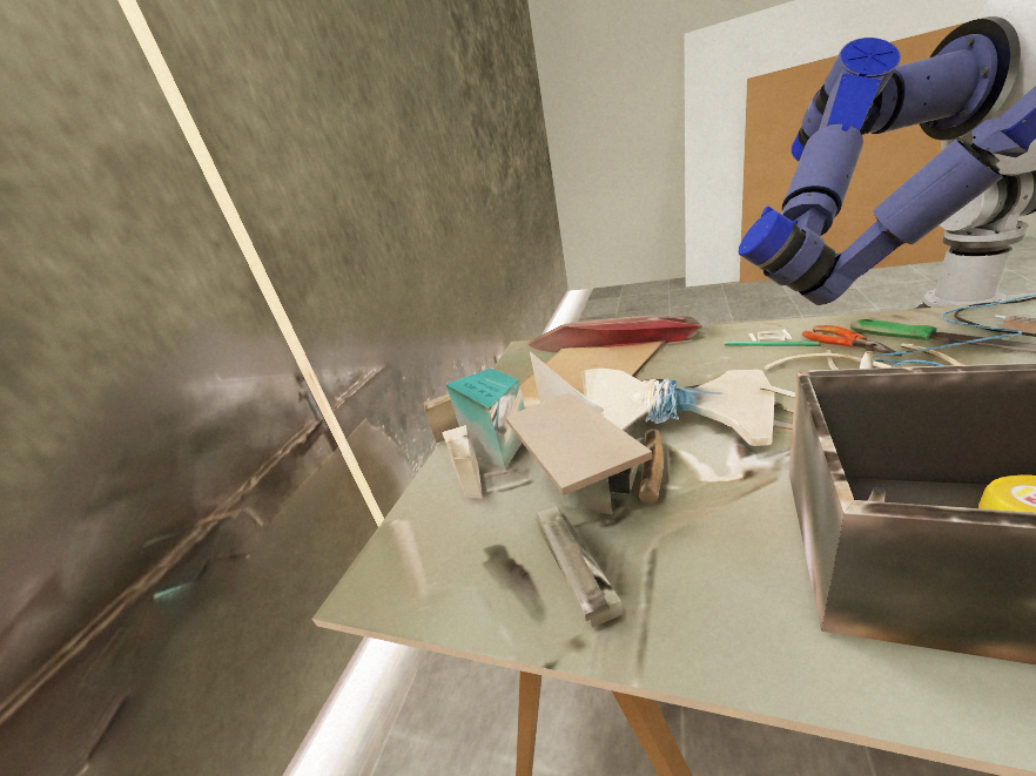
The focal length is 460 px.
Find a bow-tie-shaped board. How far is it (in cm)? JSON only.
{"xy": [637, 400], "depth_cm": 71.5}
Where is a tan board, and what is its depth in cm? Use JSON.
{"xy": [570, 427], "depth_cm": 61.5}
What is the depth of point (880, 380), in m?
0.48
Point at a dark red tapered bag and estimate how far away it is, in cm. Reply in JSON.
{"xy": [656, 330], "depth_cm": 97.5}
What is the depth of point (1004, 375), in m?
0.45
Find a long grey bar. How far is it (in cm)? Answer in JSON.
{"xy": [559, 533], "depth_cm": 52.7}
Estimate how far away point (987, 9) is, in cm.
74.2
